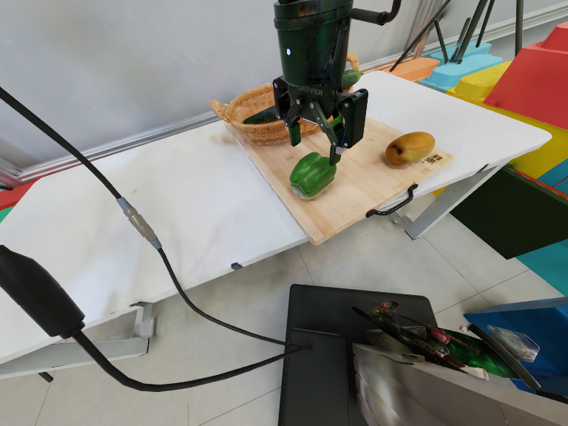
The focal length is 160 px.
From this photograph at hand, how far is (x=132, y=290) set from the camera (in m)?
0.303

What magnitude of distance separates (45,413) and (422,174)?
1.524 metres

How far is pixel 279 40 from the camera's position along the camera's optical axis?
0.170m

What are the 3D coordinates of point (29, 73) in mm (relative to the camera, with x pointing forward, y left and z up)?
(533, 824, 452)

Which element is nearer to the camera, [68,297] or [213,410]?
[68,297]

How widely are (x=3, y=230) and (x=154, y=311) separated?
0.575 metres

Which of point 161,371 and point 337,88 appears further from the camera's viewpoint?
point 161,371

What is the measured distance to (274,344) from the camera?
665mm

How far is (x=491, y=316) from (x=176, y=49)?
1.420 metres

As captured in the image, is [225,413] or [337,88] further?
[225,413]

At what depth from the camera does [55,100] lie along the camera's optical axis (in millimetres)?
594

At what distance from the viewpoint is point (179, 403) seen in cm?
60.7

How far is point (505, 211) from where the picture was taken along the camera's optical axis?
0.661 meters

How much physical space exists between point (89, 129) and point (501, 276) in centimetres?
181.7

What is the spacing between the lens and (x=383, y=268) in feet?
2.514

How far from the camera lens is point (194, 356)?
2.234ft

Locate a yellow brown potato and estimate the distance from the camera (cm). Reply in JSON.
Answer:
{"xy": [405, 148], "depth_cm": 31.6}

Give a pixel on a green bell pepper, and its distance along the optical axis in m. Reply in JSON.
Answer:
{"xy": [306, 172], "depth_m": 0.296}

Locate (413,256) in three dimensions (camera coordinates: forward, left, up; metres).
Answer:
(0.777, -0.610, -0.204)
